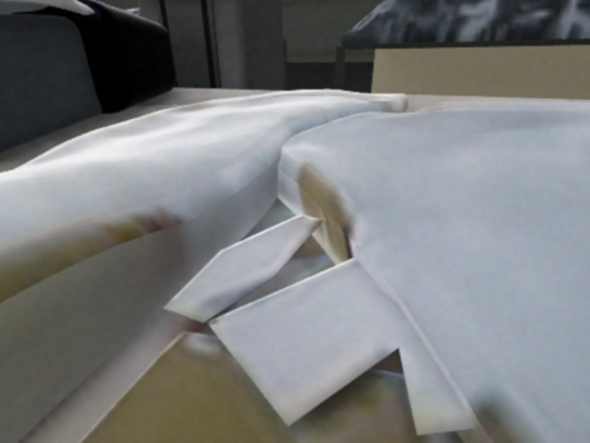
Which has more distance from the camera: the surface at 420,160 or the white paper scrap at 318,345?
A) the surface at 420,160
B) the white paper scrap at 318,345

A)

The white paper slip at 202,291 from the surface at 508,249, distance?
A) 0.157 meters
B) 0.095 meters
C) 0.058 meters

C)

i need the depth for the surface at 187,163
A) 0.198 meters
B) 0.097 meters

B)

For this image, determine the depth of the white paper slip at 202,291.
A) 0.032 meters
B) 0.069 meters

B)

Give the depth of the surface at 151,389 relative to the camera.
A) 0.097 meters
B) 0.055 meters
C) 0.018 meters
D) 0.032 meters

B)

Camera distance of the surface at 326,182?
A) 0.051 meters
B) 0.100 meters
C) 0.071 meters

B)

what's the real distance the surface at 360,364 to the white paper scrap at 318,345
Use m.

0.007 meters

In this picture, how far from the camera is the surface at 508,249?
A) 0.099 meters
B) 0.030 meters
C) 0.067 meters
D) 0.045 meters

C)

